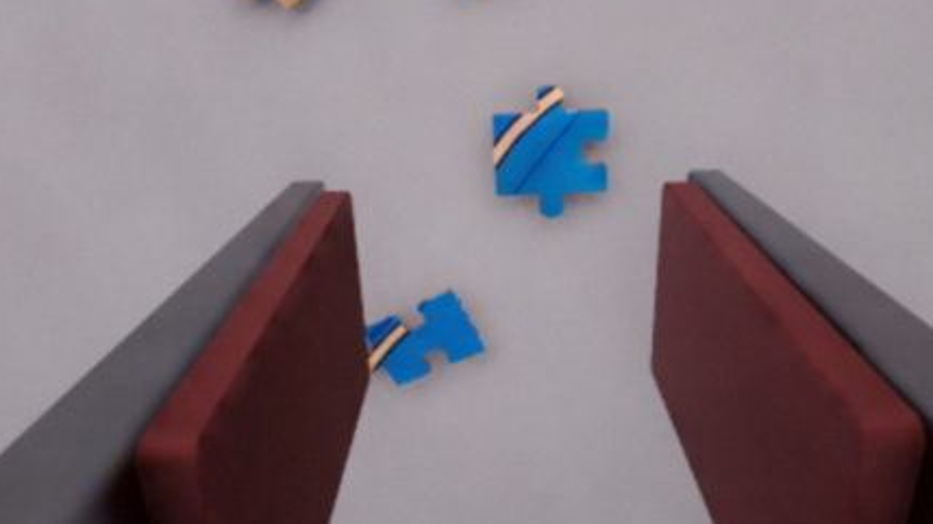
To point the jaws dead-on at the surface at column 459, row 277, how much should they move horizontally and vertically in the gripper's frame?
Move 8 mm left and 24 mm down.
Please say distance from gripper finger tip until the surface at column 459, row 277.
My estimate: 58 mm.
